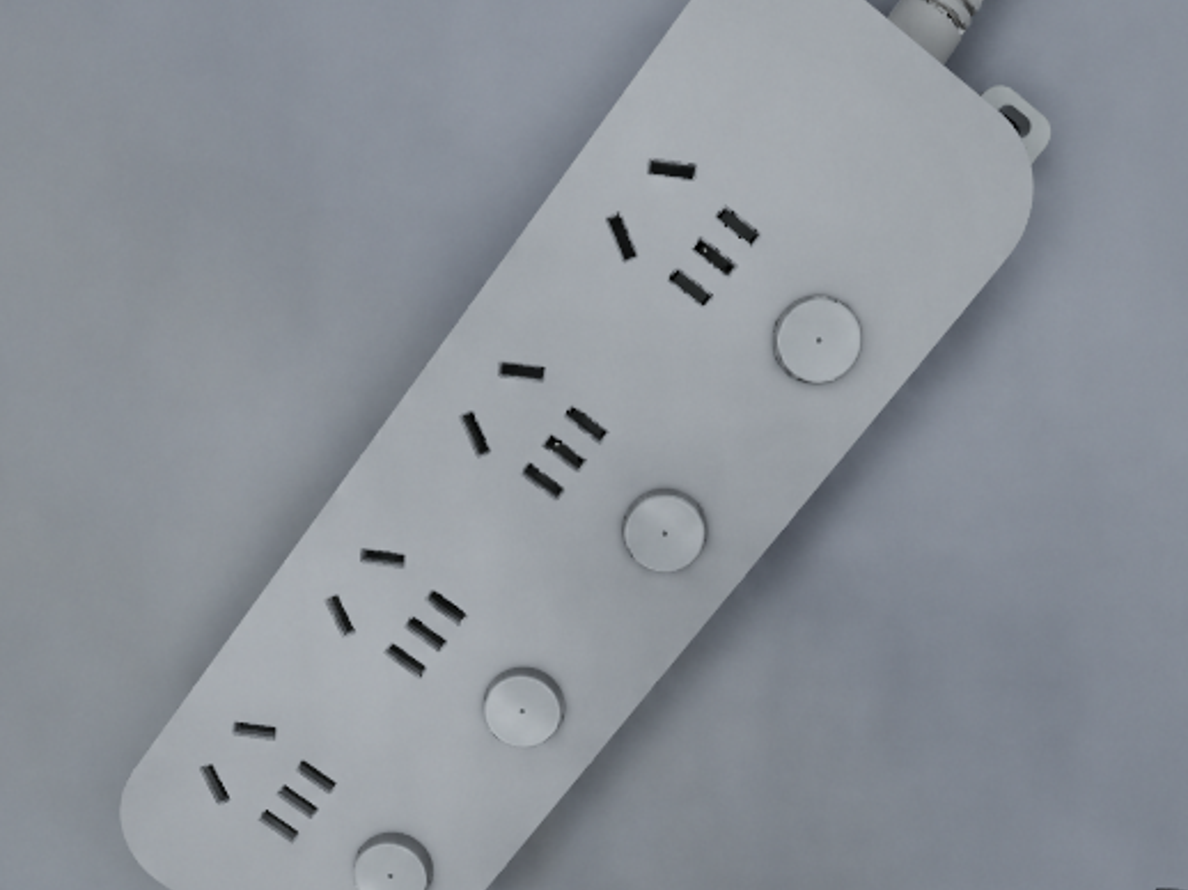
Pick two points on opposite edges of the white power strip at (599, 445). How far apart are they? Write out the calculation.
Physical span ≈ 6.6 cm
Edges: (447, 335), (757, 559)
Span in pixels = sqrt((757 - 447)^2 + (559 - 335)^2) = 382 px
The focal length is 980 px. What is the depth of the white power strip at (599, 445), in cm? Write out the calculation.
Depth = focal length * physical span / span in pixels = 980 * 6.6 / 382 = 16.9 cm
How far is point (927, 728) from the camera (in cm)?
20.9
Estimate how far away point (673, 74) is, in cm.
15.8
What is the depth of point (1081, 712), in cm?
20.7
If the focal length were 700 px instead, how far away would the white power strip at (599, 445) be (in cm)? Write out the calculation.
Depth = focal length * physical span / span in pixels = 700 * 6.6 / 382 = 12.1 cm
